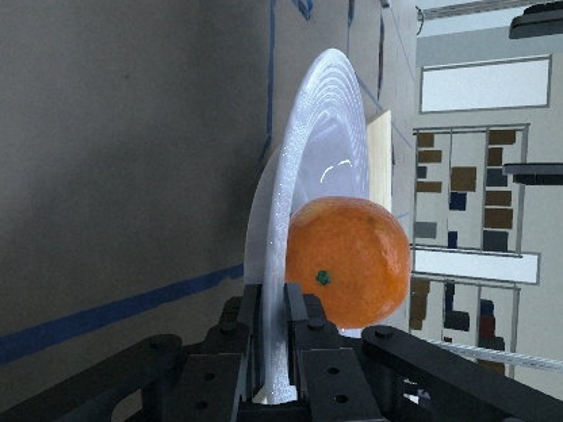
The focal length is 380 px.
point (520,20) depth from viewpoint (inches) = 9
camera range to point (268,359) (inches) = 5
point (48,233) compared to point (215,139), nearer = point (48,233)
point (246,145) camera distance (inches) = 11
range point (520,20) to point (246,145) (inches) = 8
